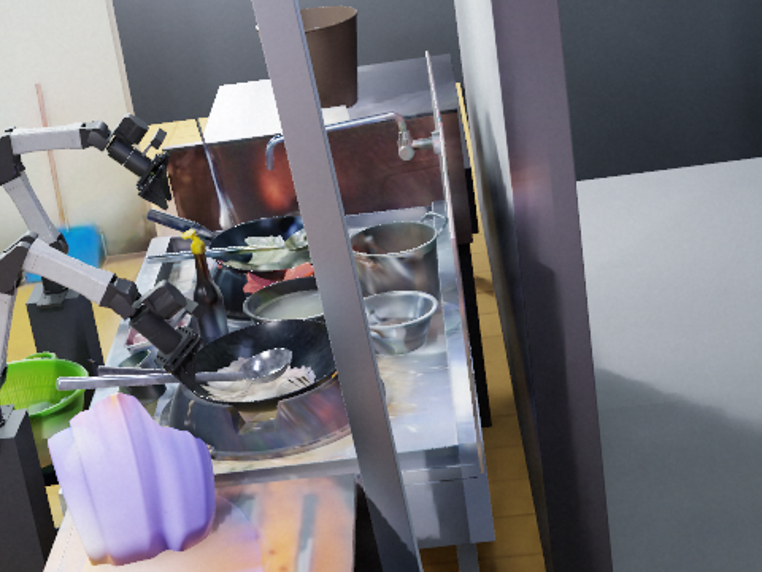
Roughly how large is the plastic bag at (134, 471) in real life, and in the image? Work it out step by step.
Real size ≈ 28.9 cm
Edges: (113, 394), (158, 554)
Apparent size = sqrt((158 - 113)^2 + (554 - 394)^2) = 166 px
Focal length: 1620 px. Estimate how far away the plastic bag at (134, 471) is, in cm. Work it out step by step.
Distance = focal length * real size / apparent size = 1620 * 28.9 / 166 = 282.0 cm
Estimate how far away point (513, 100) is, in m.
3.210
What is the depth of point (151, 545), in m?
2.795
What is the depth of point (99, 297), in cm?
337.9
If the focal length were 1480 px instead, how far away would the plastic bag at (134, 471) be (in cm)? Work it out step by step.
Distance = focal length * real size / apparent size = 1480 * 28.9 / 166 = 257.7 cm
